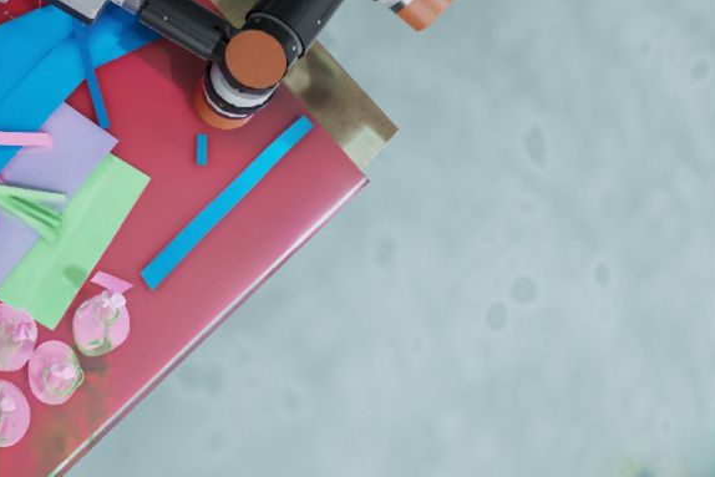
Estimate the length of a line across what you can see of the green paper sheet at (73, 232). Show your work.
Physical span ≈ 18.3 cm
Edge pixels: (23, 310), (121, 159)
Span in the image = sqrt((121 - 23)^2 + (310 - 159)^2) = 180 px
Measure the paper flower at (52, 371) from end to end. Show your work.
Physical span ≈ 5.7 cm
Edge pixels: (33, 352), (73, 392)
Span in the image = sqrt((73 - 33)^2 + (392 - 352)^2) = 57 px
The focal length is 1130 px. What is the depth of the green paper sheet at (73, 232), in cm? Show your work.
Distance from the camera = focal length * physical span / span in the image = 1130 * 18.3 / 180 = 114.9 cm
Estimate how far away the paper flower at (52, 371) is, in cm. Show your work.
Distance from the camera = focal length * physical span / span in the image = 1130 * 5.7 / 57 = 113.0 cm
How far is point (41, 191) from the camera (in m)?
1.180
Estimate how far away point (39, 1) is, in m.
1.218
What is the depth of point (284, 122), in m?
1.325
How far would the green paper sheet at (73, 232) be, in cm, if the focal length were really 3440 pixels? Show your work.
Distance from the camera = focal length * physical span / span in the image = 3440 * 18.3 / 180 = 349.7 cm
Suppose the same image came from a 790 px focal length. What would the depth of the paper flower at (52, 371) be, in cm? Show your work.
Distance from the camera = focal length * physical span / span in the image = 790 * 5.7 / 57 = 79.0 cm
